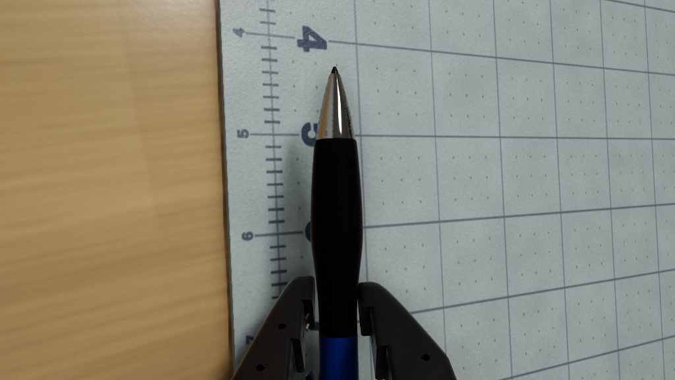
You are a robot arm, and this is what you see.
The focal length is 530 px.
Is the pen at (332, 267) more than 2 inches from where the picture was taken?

yes

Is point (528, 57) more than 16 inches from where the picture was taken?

no

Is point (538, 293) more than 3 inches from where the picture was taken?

yes

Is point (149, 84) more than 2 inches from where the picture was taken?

yes

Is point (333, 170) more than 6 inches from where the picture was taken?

no

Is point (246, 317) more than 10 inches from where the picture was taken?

no

